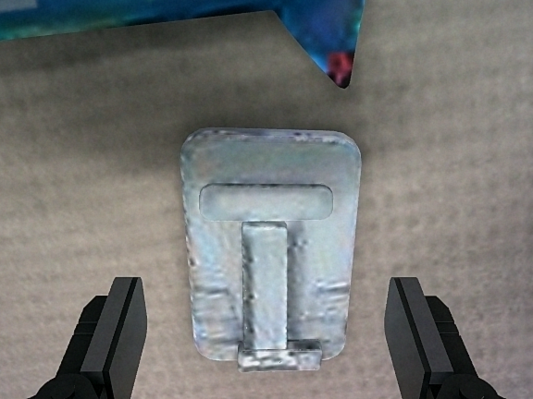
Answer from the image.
> How close are the fingertips to the light grey rectangular slab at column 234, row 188, distance-wise? Reply in plain English.
From the end effector fingertips to the light grey rectangular slab it is 0.053 m.
> Work out how much the end effector should move sideways and vertically to point at the surface at column 504, row 389. Reply in plain English.
Relative to where the gripper currently aims, the surface at column 504, row 389 lies 0.118 m right and 0.112 m down.
> remaining TCP advance to the surface at column 504, row 389? Reply in plain English.
In the gripper's forward direction, the gap from the tips to the surface at column 504, row 389 measures 0.063 m.
> How far is the surface at column 262, row 246 displaced sideways from the gripper fingers? Reply in plain English.
Measured left/right from the fingertips, the surface at column 262, row 246 sits 0.001 m left.
> Would the surface at column 262, row 246 remain out ahead of the end effector after it moves 0.03 m forward? True or false?
True.
